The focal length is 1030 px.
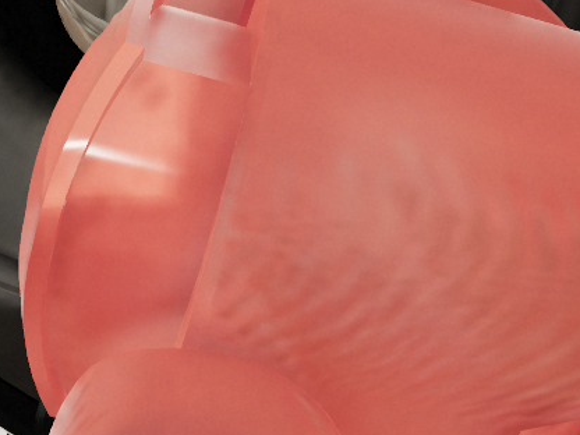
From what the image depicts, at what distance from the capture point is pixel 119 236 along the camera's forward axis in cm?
10.8

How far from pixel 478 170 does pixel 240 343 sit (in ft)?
0.097

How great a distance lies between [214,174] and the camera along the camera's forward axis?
0.105 meters

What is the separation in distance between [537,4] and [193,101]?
0.289 feet

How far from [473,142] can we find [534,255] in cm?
1.3

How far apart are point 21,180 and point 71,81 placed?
258mm

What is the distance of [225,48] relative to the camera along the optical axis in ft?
0.392

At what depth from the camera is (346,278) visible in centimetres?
10.2

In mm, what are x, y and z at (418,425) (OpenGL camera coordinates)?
(13, -21, -108)

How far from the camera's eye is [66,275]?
4.43 inches

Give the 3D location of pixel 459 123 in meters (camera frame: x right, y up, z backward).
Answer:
(0.017, 0.010, -0.107)

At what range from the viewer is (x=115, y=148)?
0.104 meters

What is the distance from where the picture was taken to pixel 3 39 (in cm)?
51.4

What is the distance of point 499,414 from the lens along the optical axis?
0.107 m

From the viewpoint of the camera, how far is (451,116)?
107 mm

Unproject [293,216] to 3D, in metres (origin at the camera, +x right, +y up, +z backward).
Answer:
(0.000, 0.000, -0.101)

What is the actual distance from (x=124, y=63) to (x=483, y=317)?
0.044 metres
